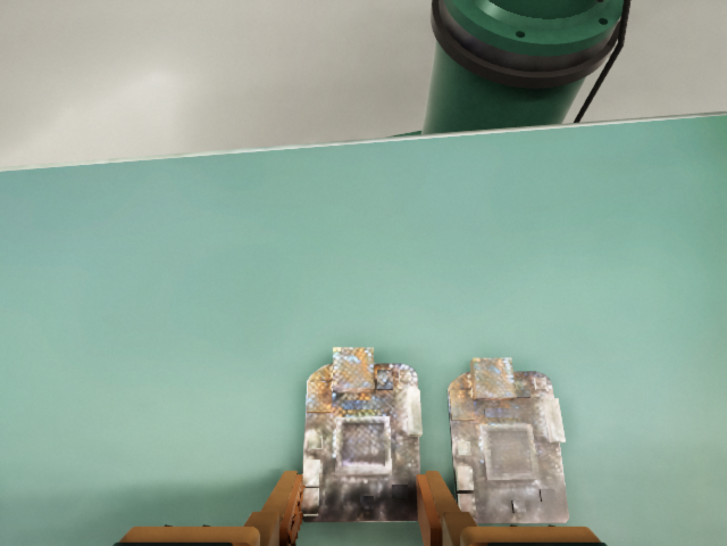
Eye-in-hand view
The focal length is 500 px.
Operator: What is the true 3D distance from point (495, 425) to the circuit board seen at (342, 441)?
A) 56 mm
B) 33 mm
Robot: A)
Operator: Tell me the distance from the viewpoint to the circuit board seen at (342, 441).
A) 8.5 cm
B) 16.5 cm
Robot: B)
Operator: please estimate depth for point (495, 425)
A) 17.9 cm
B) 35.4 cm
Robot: A)
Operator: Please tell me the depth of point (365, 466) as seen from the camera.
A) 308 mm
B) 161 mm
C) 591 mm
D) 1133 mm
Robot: B)
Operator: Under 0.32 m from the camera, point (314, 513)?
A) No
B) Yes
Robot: B)
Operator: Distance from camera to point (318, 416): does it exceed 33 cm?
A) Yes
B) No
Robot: B)
